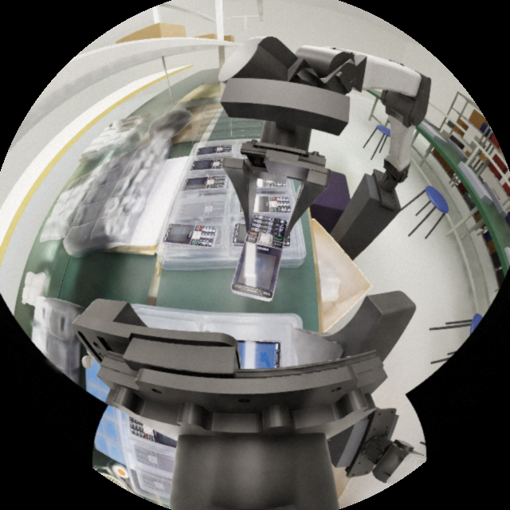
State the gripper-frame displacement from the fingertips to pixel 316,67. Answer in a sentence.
You'd move 7.4 cm to the right, 26.8 cm up and 8.6 cm forward.
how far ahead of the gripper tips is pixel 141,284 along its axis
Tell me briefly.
About 21.5 cm.
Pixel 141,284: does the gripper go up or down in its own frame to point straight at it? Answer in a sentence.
In the gripper's frame, pointing straight at pixel 141,284 requires the gripper to move down.
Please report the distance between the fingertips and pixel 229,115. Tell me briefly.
approx 18.8 cm
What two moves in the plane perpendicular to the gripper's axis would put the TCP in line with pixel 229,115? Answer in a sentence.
The sideways and vertical offset from the gripper's axis to pixel 229,115 is 1.6 cm to the left and 18.2 cm up.
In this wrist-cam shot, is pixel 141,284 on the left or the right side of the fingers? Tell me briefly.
Should be left.
